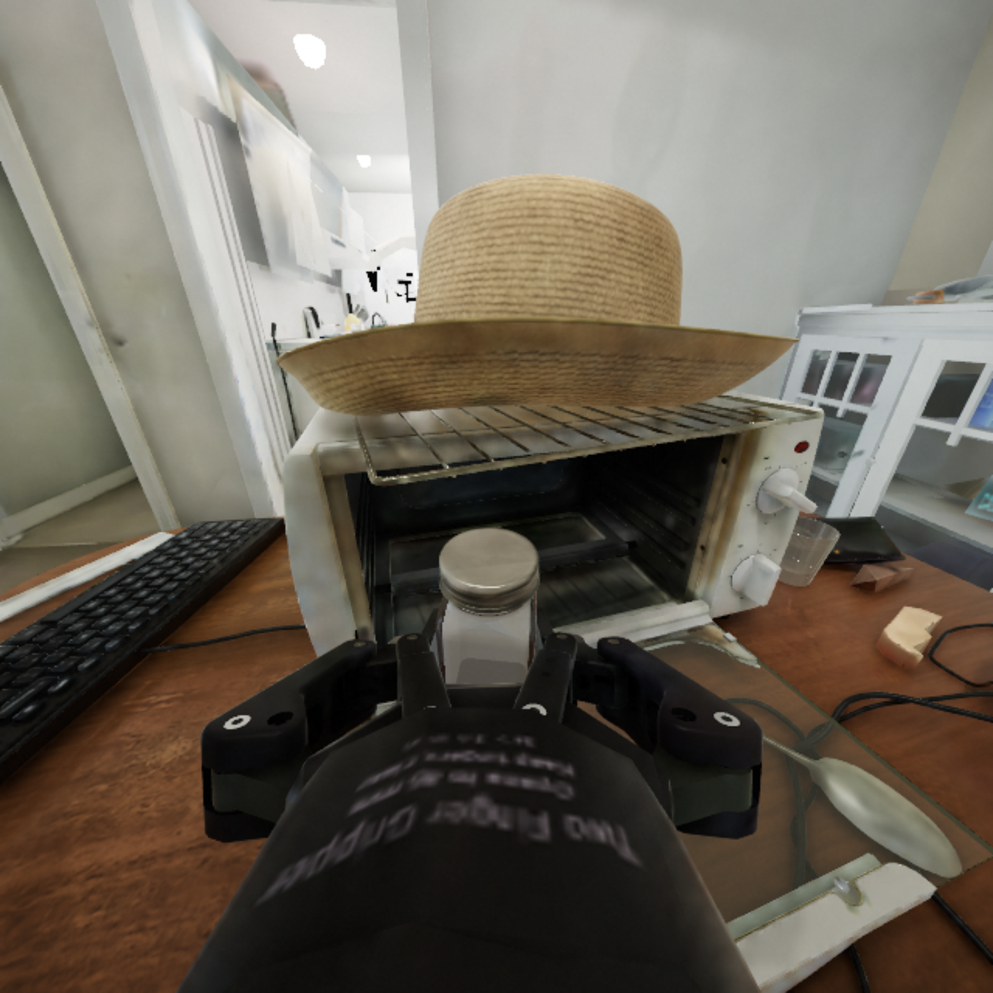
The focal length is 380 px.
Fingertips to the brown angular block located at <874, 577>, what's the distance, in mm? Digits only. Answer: 423
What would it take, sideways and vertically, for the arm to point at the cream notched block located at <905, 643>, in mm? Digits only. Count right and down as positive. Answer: (334, 56)
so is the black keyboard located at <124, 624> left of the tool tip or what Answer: yes
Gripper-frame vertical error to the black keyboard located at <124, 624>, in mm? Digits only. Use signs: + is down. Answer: 49
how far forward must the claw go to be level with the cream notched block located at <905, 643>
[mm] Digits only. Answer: 109
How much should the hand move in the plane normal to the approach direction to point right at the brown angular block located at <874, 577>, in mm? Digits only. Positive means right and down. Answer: (381, 21)
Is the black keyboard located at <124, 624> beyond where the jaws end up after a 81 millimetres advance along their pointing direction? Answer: yes
